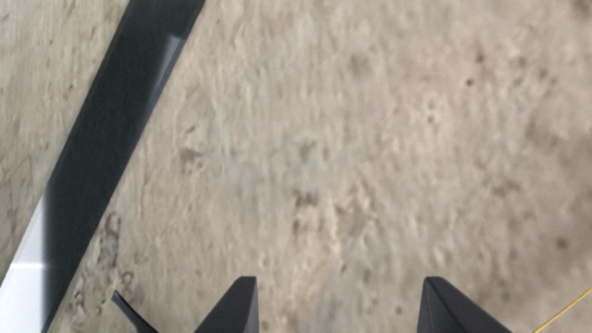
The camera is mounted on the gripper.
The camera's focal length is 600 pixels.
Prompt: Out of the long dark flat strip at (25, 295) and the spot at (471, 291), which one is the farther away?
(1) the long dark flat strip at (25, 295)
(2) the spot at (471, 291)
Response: 1

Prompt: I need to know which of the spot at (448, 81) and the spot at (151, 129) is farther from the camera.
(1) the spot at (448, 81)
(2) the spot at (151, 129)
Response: 2

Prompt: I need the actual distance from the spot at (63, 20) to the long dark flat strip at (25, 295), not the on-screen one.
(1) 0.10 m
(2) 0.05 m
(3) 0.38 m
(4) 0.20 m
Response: 4

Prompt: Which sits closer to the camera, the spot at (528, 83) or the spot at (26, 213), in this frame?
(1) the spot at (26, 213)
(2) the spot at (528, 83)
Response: 2

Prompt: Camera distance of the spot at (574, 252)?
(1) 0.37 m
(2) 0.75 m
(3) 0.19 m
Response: 3

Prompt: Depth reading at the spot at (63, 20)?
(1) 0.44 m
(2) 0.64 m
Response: 1

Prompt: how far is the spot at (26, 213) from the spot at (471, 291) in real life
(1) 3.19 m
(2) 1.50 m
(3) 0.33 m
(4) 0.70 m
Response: 3

